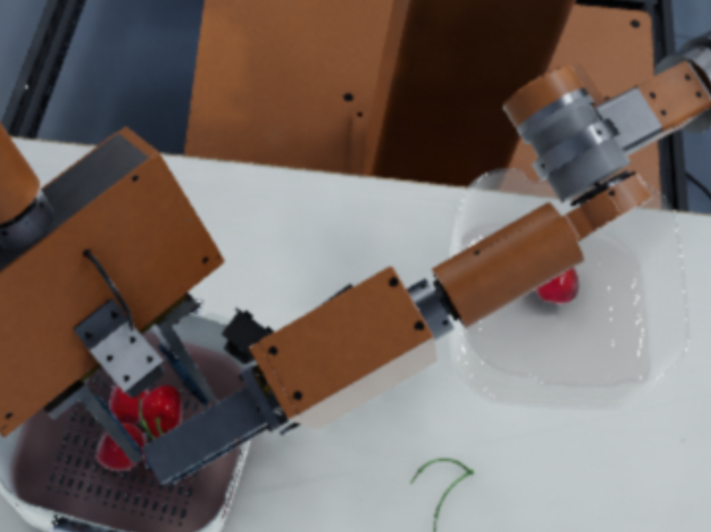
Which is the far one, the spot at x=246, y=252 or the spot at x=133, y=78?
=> The spot at x=133, y=78.
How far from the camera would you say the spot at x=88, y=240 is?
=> 0.734 m.
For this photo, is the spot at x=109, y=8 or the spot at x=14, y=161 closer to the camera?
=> The spot at x=14, y=161.
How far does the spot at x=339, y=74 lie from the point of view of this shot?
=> 1.668 m.
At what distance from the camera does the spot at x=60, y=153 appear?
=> 1.008 m.
